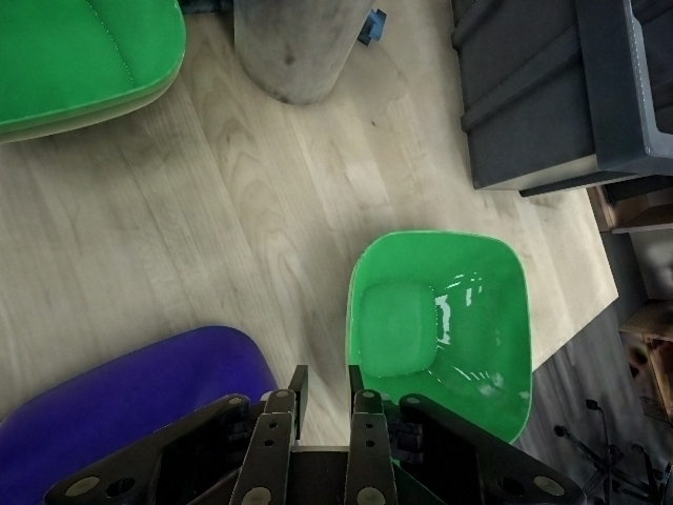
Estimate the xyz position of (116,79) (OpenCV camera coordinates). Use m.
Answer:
(-0.183, -0.144, 0.211)

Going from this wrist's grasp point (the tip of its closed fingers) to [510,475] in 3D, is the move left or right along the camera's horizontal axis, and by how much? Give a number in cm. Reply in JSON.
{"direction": "right", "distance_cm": 5.1}

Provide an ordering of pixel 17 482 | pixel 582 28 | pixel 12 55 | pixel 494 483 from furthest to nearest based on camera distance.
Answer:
pixel 582 28 → pixel 12 55 → pixel 17 482 → pixel 494 483

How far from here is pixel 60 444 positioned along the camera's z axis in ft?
0.47

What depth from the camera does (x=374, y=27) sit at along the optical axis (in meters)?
0.28

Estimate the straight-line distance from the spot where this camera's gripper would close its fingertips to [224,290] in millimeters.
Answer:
133

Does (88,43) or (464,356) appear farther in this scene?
(464,356)

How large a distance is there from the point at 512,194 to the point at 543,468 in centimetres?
40.6

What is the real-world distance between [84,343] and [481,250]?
1.180 feet

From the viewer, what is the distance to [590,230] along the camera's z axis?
17.75 inches

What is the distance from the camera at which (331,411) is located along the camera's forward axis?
261 mm

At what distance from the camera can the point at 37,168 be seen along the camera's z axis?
19.3cm

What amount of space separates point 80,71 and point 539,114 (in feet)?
1.38

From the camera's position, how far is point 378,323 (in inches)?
11.09

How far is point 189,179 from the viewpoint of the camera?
0.23m

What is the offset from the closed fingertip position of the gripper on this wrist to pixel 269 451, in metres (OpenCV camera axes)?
(-0.013, -0.024, -0.085)

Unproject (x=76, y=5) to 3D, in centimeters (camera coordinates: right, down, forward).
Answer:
(-21.0, -19.9, 20.5)

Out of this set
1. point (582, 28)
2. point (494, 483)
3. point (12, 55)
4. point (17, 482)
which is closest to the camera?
point (494, 483)

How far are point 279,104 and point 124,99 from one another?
146 mm

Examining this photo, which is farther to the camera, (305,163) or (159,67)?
(305,163)

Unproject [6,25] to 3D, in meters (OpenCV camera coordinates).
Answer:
(-0.246, -0.169, 0.189)

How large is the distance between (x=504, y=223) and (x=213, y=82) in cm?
40.5

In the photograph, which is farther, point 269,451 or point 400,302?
point 400,302

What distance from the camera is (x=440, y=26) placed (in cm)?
35.6

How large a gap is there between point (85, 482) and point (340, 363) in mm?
222

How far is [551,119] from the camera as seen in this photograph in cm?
25.5

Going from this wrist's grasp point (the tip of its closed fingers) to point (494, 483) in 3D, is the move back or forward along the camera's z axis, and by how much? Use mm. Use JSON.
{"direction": "back", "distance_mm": 91}
